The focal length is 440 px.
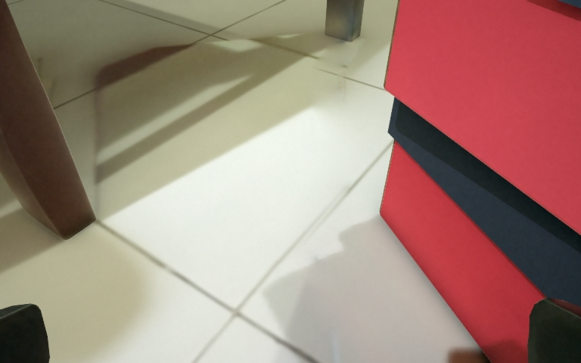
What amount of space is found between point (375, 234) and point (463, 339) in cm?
8.9

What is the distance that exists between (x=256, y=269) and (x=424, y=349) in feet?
0.362

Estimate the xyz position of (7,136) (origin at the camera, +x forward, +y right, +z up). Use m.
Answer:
(0.241, -0.154, 0.024)

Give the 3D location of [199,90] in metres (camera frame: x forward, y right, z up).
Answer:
(0.462, -0.095, 0.095)

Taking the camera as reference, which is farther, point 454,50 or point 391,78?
point 391,78

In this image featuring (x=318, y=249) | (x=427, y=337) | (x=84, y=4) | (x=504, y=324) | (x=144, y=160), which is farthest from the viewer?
(x=84, y=4)

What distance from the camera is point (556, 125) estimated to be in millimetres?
154

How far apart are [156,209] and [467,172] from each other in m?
0.216

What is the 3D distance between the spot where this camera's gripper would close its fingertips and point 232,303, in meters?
0.190

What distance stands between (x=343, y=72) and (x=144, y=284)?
0.328 m

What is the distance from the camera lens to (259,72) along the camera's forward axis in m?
0.496

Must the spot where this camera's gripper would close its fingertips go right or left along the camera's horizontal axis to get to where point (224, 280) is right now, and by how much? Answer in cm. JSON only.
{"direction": "left", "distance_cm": 4.1}

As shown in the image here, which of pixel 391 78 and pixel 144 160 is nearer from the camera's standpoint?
pixel 391 78

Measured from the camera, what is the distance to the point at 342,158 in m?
0.378

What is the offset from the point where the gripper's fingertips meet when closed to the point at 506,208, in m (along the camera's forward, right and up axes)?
(0.114, 0.098, 0.016)

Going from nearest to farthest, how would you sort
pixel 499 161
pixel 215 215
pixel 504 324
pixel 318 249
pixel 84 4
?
pixel 499 161
pixel 504 324
pixel 318 249
pixel 215 215
pixel 84 4

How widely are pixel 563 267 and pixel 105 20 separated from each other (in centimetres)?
61.2

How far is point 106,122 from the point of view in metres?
0.414

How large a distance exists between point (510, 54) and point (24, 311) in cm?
16.7

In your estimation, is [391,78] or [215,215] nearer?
[391,78]

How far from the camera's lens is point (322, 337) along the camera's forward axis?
250 millimetres

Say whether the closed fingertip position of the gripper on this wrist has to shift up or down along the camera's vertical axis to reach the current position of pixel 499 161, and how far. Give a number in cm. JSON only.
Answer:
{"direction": "up", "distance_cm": 3.6}

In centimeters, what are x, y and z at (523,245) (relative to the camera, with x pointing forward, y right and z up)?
(19.5, 10.2, -2.8)

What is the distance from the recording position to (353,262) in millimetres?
292

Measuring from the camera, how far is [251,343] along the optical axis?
24.7 centimetres

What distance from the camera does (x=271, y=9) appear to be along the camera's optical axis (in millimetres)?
648

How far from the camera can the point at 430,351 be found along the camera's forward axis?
24.5cm
